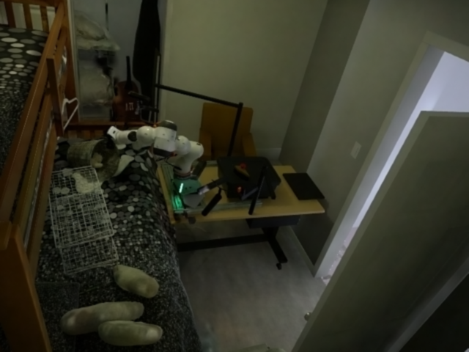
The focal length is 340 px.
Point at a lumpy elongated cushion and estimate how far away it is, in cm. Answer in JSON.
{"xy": [83, 322], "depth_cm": 146.2}
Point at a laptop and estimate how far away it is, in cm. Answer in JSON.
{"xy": [297, 184], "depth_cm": 286.9}
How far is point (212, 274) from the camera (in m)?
2.911
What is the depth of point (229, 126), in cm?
358.1
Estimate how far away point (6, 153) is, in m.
1.128
